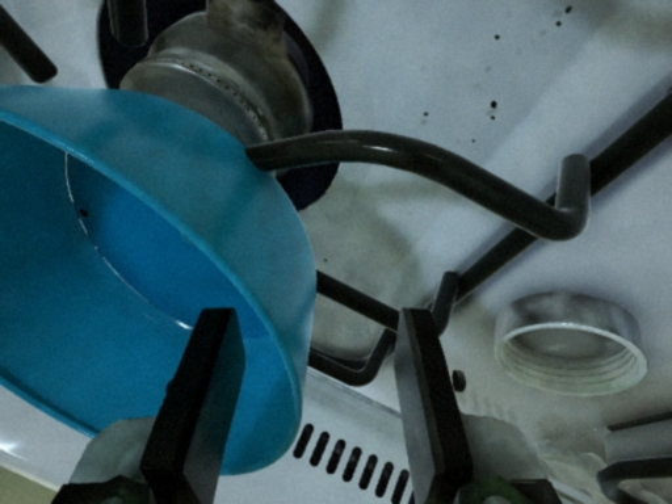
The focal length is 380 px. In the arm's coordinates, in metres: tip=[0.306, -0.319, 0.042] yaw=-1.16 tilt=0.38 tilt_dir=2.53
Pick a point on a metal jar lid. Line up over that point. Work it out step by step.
Metal jar lid: pixel (588, 355)
Spot straight below the gripper: (388, 162)
Offset right in the picture ≈ 0.088 m
Offset up in the picture ≈ -0.047 m
Picture right, in the arm's axes = (cos(yaw), sin(yaw)) = (cos(-1.16), sin(-1.16)) = (0.399, -0.917)
Picture up, in the arm's axes = (-sin(yaw), cos(yaw)) = (0.917, 0.399)
Move = offset right × picture right + offset up × picture up = 0.088 × (0.399, -0.917) + (-0.047) × (0.917, 0.399) = (-0.008, -0.099) m
Target = tip + move = (0.306, -0.319) + (-0.008, -0.099) = (0.298, -0.418) m
Distance to move = √((-0.008)² + (-0.099)²) = 0.099 m
Lined up before the move (within 0.02 m)? 0.099 ≥ 0.02, so no
